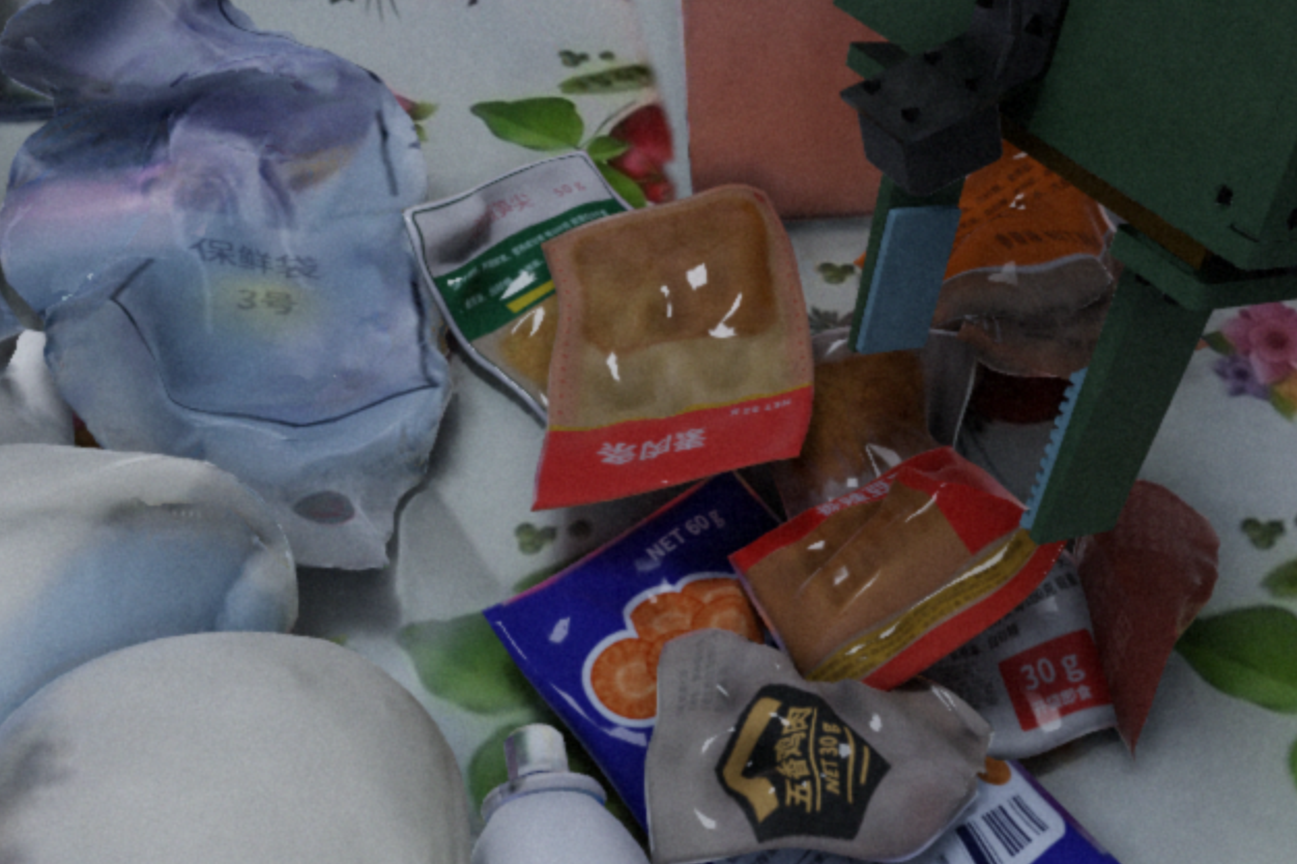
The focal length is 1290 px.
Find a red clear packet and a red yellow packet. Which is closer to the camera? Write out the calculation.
Red clear packet: at (635, 338), depth ~ 44.2 cm
Red yellow packet: at (889, 558), depth ~ 35.2 cm
Compare the depths: 35.2 < 44.2
Closer to the camera: red yellow packet
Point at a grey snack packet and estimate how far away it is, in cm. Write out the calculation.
Location: (800, 771)
Edge pixels: (648, 747), (987, 747)
Span in the image = 987 - 648 = 339 px
Actual span ~ 9.0 cm
Depth = focal length * actual span / span in the image = 1290 * 9.0 / 339 = 34.2 cm
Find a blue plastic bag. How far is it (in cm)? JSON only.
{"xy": [264, 175], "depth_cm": 48.6}
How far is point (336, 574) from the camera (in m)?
0.407
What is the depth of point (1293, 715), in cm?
38.0
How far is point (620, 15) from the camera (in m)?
0.594
